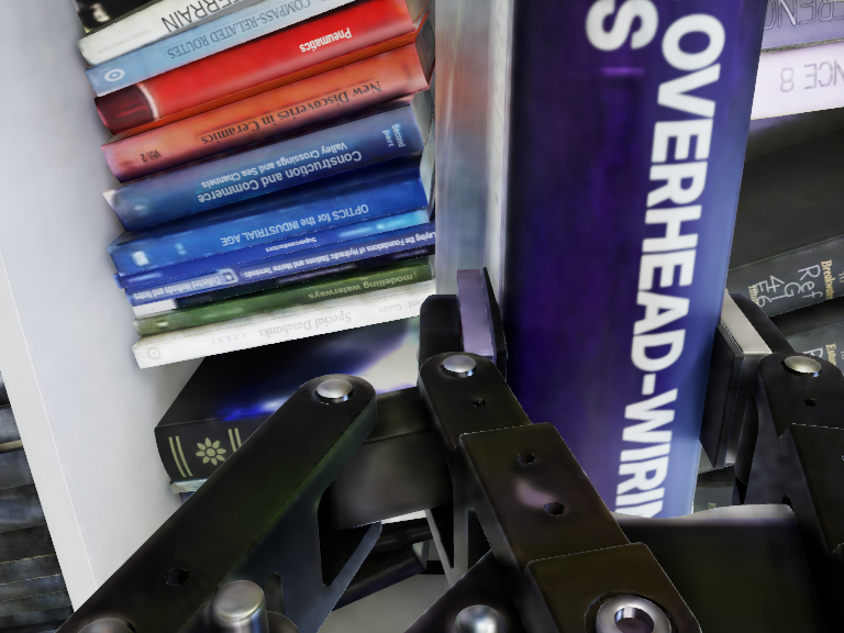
**how far do I still have to push forward to be even with the white book near (320, 314)
Options: 1.771 m | 0.823 m | 0.383 m**
0.383 m

**To point directly at the white book near (320, 314), which way does the arm need to shift in the wrist camera view, upward or downward?
Options: up | down**
down

**Should the hand be moved left or right to match up with the white book near (320, 314)?
Options: right | left**
left

